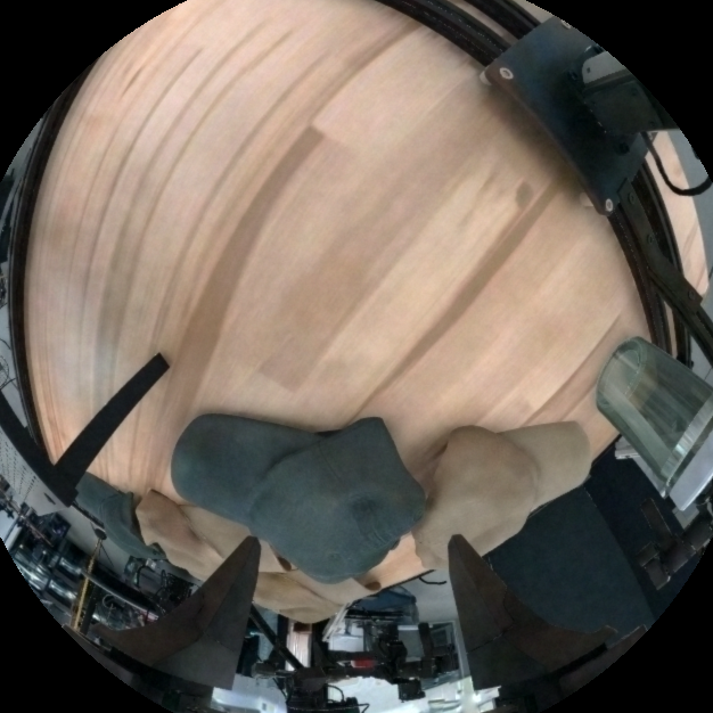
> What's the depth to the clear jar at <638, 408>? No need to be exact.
14 cm
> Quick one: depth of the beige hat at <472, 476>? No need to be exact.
17 cm
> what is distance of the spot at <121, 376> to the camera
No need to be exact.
19 cm
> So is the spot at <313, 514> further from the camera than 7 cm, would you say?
yes
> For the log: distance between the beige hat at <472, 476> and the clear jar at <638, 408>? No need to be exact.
16 cm
